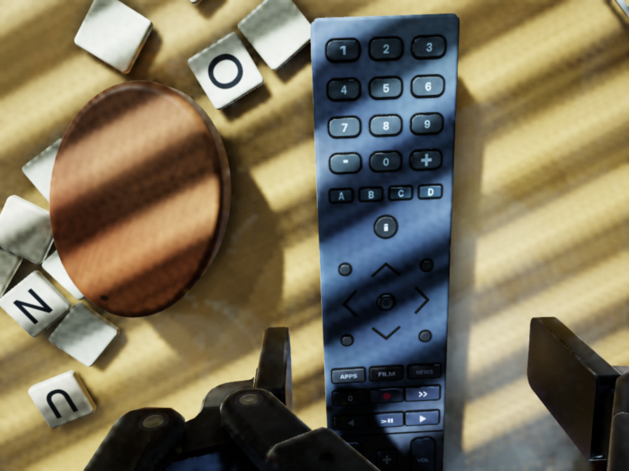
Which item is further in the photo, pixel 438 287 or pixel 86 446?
pixel 86 446

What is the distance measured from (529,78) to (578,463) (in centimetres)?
16.0

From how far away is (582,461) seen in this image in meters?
0.235

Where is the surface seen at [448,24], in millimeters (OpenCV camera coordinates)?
(38, -61, 161)

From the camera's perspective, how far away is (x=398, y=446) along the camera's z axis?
20.7cm

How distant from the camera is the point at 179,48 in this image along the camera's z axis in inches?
7.26

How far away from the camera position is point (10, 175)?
7.60 inches

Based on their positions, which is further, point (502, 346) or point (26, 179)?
point (502, 346)

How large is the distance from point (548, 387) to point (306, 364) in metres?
0.094

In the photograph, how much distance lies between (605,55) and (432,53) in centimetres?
7.1

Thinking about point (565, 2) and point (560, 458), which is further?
point (560, 458)

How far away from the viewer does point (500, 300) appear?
213 mm

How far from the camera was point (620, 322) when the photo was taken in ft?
0.716

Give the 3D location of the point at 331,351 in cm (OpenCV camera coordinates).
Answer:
(0.6, 4.0, 19.3)

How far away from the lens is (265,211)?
0.200m

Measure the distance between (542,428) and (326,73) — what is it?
16.8 cm

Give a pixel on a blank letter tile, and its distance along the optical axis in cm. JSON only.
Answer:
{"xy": [285, 22], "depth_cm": 17.9}

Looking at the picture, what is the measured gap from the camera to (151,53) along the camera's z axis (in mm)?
184
